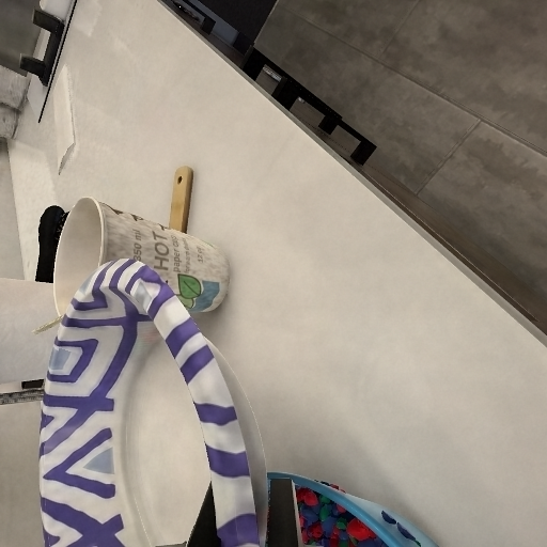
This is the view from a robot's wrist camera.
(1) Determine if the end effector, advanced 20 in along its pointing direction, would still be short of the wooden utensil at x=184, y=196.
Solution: nope
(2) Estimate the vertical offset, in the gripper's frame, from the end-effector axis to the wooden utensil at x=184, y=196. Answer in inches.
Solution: 6.4 in up
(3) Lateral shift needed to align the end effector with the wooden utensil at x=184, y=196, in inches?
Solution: 3.2 in left
